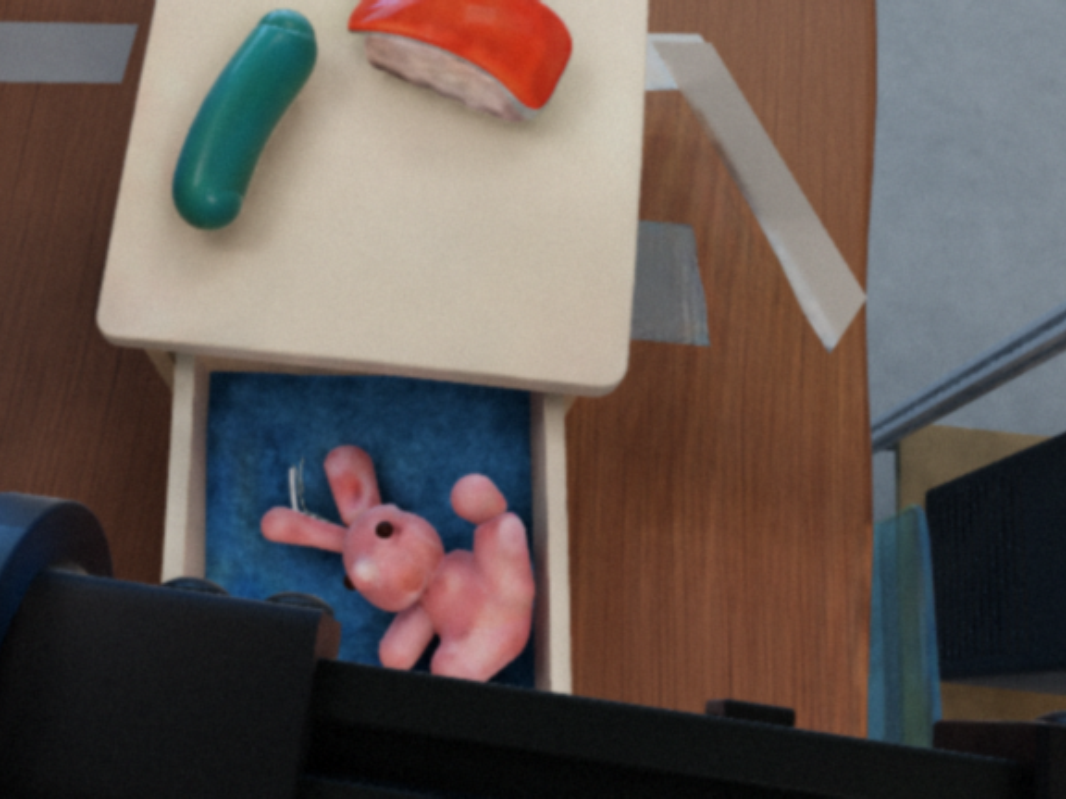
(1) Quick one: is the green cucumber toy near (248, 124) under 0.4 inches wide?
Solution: No
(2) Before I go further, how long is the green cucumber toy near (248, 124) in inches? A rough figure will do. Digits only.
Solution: 3
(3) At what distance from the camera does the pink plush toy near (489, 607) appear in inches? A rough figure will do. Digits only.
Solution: 12
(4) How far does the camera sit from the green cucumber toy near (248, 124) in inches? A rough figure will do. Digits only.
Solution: 12
